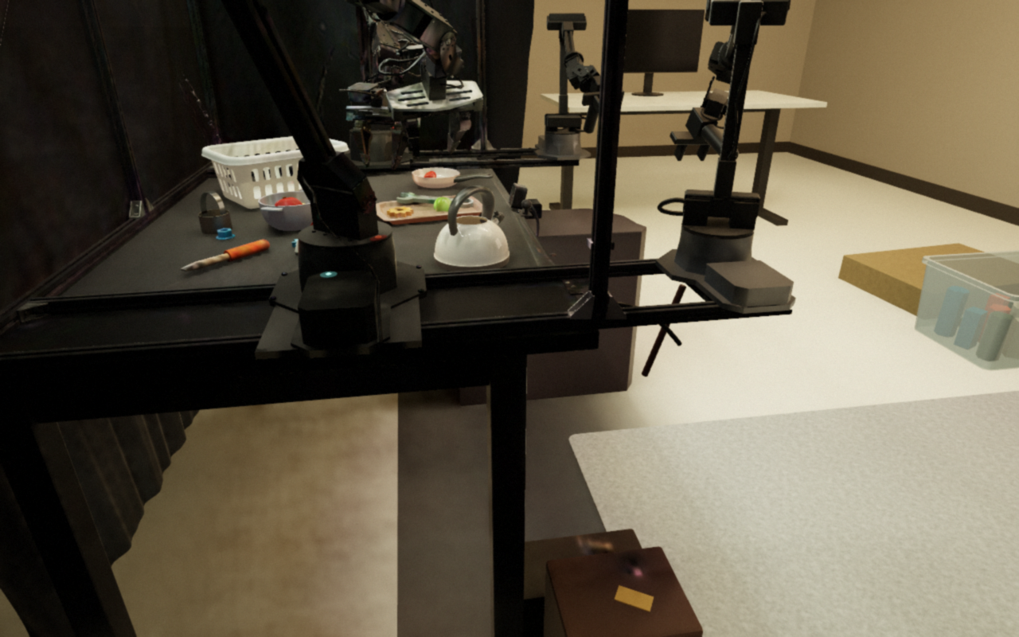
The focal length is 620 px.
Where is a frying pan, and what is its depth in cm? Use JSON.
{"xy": [454, 175], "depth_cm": 154.8}
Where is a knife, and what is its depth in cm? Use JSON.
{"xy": [226, 255], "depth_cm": 101.3}
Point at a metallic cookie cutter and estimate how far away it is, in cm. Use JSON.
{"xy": [213, 216], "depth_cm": 114.6}
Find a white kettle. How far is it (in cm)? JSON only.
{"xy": [466, 250], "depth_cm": 96.2}
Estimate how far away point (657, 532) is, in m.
1.497
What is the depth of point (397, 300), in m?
0.805
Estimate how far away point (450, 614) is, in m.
1.295
